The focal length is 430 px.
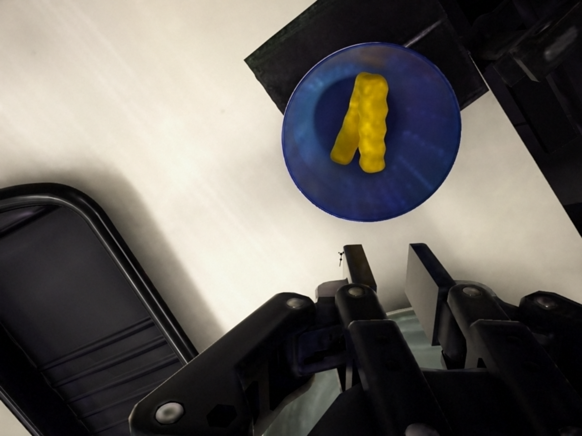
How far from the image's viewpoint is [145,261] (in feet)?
0.988

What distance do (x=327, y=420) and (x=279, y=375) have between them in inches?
1.65

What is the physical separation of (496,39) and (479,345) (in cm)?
24.1

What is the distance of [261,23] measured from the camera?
0.810 ft

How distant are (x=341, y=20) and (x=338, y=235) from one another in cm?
13.2

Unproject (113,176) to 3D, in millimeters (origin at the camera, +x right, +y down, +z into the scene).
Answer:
(-116, -27, 282)

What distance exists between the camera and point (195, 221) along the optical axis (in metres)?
0.290

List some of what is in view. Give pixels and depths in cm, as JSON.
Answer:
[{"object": "yellow stick", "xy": [374, 85], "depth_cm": 20.7}]

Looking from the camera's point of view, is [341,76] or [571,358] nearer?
[571,358]

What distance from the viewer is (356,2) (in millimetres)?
241

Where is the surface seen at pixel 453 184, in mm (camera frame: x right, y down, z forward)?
(103, -21, 273)

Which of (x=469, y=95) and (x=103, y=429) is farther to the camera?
(x=103, y=429)

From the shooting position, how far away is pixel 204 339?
321mm

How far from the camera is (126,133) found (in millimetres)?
272

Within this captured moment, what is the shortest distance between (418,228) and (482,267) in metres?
0.053

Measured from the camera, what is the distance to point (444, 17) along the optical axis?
24.1cm

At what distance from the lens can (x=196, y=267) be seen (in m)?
0.301

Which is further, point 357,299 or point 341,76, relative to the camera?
point 341,76
